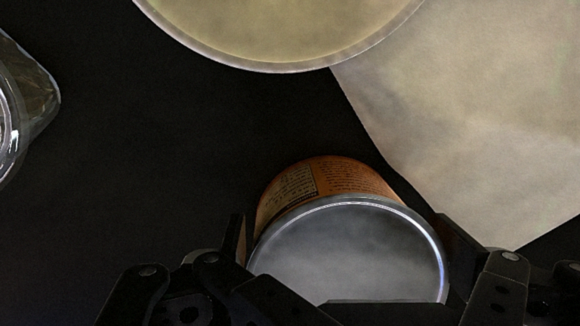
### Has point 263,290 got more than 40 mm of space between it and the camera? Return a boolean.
True

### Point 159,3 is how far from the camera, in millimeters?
108 mm from the camera.

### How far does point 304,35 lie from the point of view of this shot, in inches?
Estimated at 5.1 in.

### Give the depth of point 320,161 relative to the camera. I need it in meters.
0.176 m from the camera.

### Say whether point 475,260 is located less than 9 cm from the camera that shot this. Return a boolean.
False

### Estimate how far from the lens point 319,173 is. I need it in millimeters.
Around 157 mm.

